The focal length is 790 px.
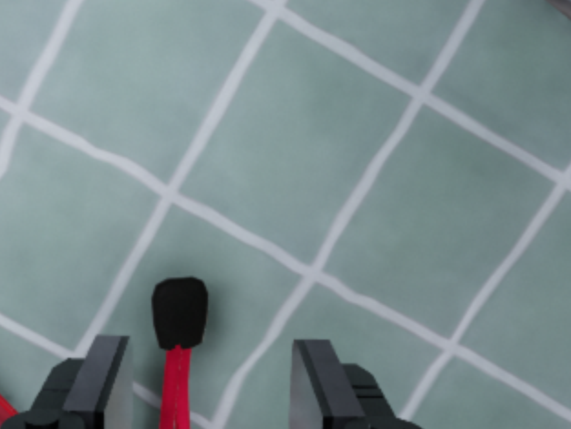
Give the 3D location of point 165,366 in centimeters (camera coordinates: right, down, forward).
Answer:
(-2.9, 3.6, 18.4)

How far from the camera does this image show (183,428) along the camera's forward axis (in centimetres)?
19.0

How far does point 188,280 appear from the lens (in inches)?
7.10

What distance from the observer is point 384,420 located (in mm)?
115

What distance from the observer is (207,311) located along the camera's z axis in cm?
18.4

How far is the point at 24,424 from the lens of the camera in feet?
0.354

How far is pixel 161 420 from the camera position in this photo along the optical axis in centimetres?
18.6

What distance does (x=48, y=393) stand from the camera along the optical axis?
0.432 ft

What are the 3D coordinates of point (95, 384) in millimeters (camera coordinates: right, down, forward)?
(-31, 28, 127)

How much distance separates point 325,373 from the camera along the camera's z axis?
138 mm

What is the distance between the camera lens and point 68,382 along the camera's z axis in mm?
137
